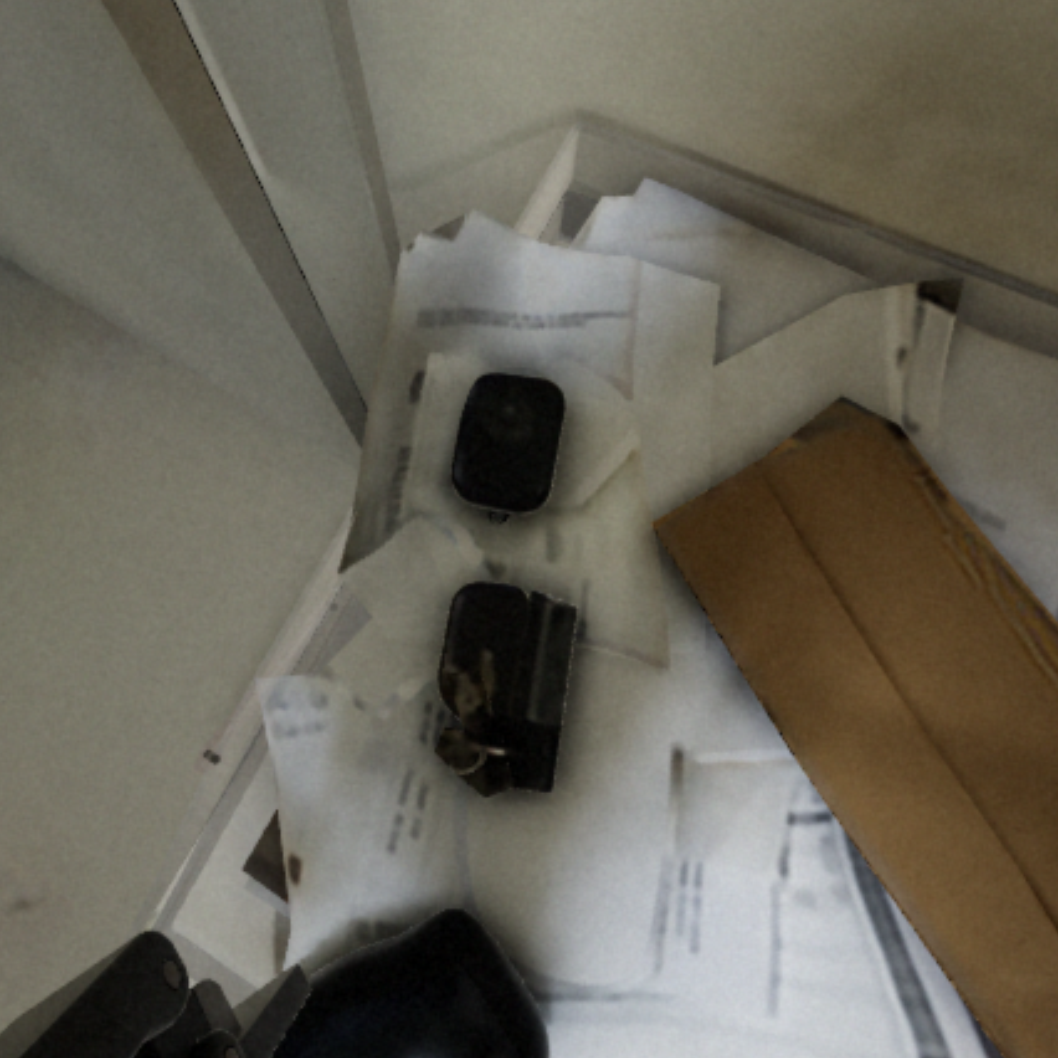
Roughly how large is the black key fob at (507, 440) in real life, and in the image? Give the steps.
Actual size ~ 6.0 cm
Edge pixels: (492, 526), (520, 375)
Size in pixels = sqrt((520 - 492)**2 + (526 - 375)**2) = 154 px
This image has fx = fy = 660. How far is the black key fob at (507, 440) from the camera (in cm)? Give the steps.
Distance from the camera = focal length * actual size / size in pixels = 660 * 6.0 / 154 = 25.7 cm
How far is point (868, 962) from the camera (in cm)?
20.6
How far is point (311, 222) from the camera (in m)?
0.461
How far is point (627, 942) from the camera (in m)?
0.219
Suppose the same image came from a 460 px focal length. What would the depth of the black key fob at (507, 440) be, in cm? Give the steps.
Distance from the camera = focal length * actual size / size in pixels = 460 * 6.0 / 154 = 17.9 cm
